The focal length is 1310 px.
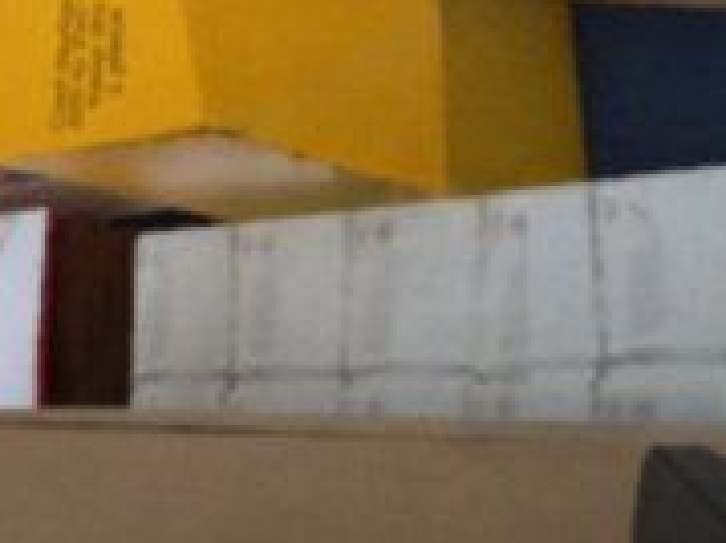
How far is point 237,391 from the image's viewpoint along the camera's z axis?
41.7cm

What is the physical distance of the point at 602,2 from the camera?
0.507m

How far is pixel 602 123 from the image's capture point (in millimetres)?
502

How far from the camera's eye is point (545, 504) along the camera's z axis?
176 millimetres

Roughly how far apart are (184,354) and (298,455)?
205 mm

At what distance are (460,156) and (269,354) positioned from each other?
87 mm

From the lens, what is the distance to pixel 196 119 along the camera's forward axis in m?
0.310

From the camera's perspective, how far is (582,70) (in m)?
0.507

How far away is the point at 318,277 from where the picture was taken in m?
0.409

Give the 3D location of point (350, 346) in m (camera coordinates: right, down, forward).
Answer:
(-0.004, 0.022, 0.402)

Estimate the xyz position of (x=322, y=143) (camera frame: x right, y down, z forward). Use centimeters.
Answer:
(-1.0, -3.2, 33.1)

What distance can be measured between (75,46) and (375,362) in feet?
0.431

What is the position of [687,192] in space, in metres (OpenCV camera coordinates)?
(0.084, -0.022, 0.367)

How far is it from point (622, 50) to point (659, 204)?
147 millimetres

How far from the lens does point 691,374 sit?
36.3 centimetres

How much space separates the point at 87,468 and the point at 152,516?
0.048 m

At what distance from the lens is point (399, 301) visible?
1.304 ft
